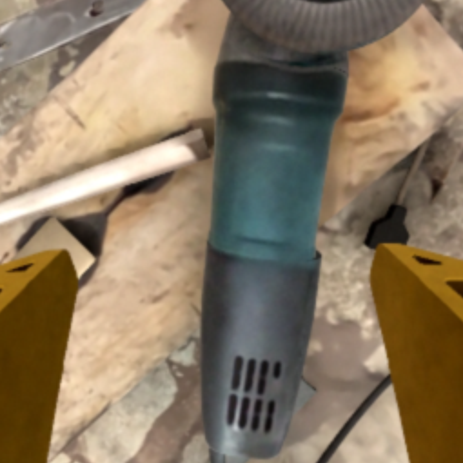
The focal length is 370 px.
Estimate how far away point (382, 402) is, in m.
0.377
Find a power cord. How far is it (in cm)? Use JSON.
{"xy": [385, 385], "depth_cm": 36.1}
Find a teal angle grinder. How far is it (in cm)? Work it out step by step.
Pixel: (264, 331)
Opposite edges: (207, 241), (320, 257)
Size in the image = √((320 − 207)² + (257 − 241)²) = 114 px
Real size ≈ 5.9 cm
Distance from the camera = focal length × real size ÷ size in the image = 370 × 5.9 ÷ 114 = 19.1 cm
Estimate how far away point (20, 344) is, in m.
0.074
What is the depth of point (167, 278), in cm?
23.7
